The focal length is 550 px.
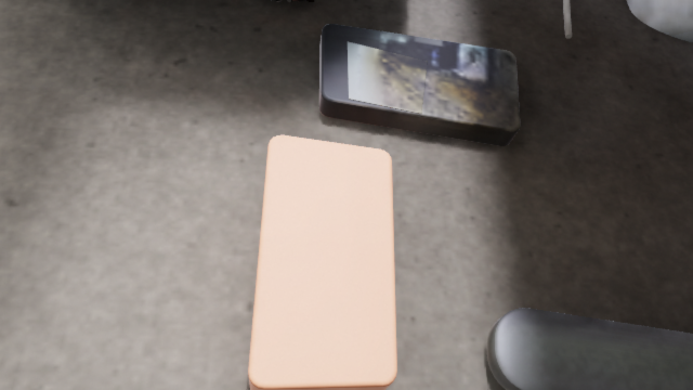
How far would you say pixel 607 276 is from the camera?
538mm

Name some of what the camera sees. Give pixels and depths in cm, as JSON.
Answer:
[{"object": "peach case", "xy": [308, 311], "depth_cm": 42.1}]

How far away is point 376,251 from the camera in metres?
0.452

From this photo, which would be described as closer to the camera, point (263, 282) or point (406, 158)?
point (263, 282)

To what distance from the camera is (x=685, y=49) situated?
0.716 meters

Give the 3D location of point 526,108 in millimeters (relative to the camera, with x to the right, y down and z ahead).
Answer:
(205, -98, 631)

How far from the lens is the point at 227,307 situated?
1.562ft

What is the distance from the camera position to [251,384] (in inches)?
15.58

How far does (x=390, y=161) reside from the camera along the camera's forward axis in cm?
49.8

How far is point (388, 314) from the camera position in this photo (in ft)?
1.403

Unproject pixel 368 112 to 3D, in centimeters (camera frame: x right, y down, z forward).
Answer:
(2.3, -8.5, 57.2)

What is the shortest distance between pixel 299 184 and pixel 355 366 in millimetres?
158

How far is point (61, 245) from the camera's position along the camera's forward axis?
1.588ft

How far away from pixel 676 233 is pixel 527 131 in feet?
0.598

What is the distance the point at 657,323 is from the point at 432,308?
21.6cm

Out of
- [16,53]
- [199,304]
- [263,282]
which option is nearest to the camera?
[263,282]

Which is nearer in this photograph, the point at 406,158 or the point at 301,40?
the point at 406,158

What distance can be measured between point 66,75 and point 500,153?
0.462 meters
